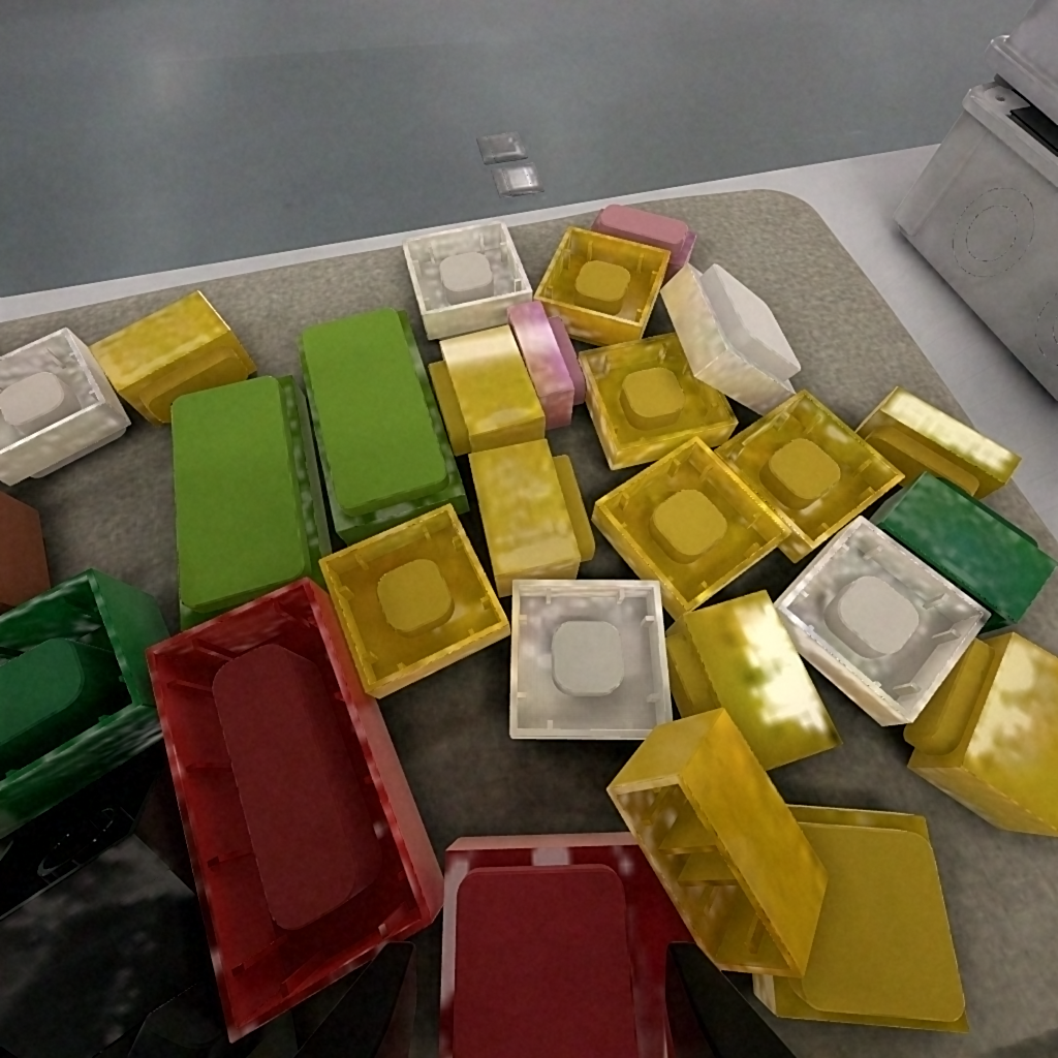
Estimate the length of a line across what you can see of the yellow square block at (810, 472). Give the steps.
True span ≈ 3.2 cm
Endpoints: (765, 415), (849, 521)
Span in the image = √((849 - 765)² + (521 - 415)²) = 135 px
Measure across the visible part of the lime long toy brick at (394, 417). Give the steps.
True span ≈ 3.2 cm
Endpoints: (317, 440), (437, 405)
Span in the image = √((437 - 317)² + (440 - 405)²) = 125 px
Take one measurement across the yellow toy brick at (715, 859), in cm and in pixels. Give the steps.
True span ≈ 2.5 cm
Endpoints: (665, 890), (792, 814)
Span in the image = √((792 - 665)² + (890 - 814)²) = 148 px
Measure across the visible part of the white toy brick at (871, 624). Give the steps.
True span ≈ 3.3 cm
Endpoints: (829, 680), (920, 561)
Span in the image = √((920 - 829)² + (680 - 561)²) = 150 px
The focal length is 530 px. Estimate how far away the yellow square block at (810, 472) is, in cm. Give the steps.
Distance from the camera = focal length · true span / span in the image = 530 · 3.2 / 135 = 12.6 cm
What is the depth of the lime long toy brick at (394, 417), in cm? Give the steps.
Distance from the camera = focal length · true span / span in the image = 530 · 3.2 / 125 = 13.6 cm
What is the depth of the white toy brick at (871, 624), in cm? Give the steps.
Distance from the camera = focal length · true span / span in the image = 530 · 3.3 / 150 = 11.7 cm
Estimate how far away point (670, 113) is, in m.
1.557
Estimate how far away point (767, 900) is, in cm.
7.7
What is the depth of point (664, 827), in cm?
9.1
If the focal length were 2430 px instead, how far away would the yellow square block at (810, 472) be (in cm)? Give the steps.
Distance from the camera = focal length · true span / span in the image = 2430 · 3.2 / 135 = 57.6 cm
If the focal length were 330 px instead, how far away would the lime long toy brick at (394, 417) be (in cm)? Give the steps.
Distance from the camera = focal length · true span / span in the image = 330 · 3.2 / 125 = 8.4 cm
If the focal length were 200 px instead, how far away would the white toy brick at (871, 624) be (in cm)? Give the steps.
Distance from the camera = focal length · true span / span in the image = 200 · 3.3 / 150 = 4.4 cm
